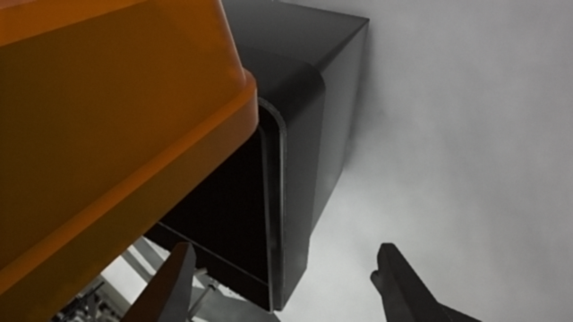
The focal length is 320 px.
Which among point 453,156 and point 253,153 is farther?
point 253,153

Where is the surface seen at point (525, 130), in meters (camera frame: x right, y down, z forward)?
(0.160, -0.021, 0.215)

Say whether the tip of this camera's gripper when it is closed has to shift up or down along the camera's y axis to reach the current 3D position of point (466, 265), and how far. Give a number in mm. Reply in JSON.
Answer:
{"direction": "down", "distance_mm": 71}

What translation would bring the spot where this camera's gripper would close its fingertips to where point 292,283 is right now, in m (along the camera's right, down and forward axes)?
(0.004, 0.053, 0.106)

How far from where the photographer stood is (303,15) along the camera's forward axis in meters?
0.22

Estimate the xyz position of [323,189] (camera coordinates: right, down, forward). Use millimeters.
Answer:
(30, 23, 255)

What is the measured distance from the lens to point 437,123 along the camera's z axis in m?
0.24

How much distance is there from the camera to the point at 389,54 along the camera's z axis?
23.1 cm

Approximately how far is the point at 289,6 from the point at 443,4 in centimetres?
10.4

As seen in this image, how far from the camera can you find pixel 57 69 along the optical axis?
1.98 inches

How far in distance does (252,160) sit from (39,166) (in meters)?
0.28

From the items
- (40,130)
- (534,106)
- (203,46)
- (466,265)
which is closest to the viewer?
(40,130)

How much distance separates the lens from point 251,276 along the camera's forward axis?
0.24 m

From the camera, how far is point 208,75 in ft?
0.25

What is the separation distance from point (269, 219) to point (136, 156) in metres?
0.10

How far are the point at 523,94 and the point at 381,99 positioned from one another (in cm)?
9.1

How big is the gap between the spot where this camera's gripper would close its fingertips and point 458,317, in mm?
127

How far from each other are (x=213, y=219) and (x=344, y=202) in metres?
0.14

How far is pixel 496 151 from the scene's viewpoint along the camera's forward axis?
233 millimetres

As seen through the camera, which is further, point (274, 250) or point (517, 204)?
point (517, 204)

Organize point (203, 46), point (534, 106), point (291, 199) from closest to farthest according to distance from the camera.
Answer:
point (203, 46), point (291, 199), point (534, 106)

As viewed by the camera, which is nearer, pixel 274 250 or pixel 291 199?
pixel 291 199

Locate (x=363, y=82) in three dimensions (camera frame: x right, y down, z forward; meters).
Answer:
(0.061, -0.062, 0.255)

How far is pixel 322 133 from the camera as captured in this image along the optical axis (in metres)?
0.20

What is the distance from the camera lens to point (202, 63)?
7.5 cm

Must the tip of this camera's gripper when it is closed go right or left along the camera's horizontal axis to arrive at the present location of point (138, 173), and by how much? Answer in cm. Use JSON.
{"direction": "left", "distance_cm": 3.0}

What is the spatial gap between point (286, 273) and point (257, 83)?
0.12 m
